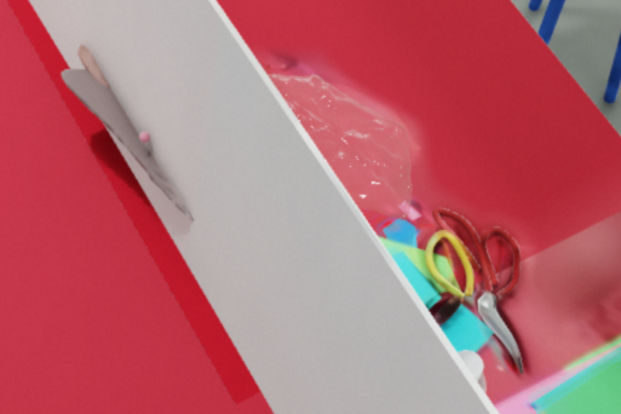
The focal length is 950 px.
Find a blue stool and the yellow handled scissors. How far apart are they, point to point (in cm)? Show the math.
Blue stool: at (615, 69), depth ~ 230.3 cm
Yellow handled scissors: at (448, 306), depth ~ 119.3 cm
Offset across the image ~ 69.5 cm
Depth offset = 230.3 - 119.3 = 111.0 cm
Straight-line distance = sqrt(offset across the image**2 + depth offset**2) = sqrt(69.5**2 + 111.0**2) = 131.0 cm
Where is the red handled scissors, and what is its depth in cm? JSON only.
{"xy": [490, 315], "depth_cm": 120.8}
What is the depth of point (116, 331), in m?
1.115
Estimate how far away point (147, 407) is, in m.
1.078
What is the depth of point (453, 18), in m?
1.444
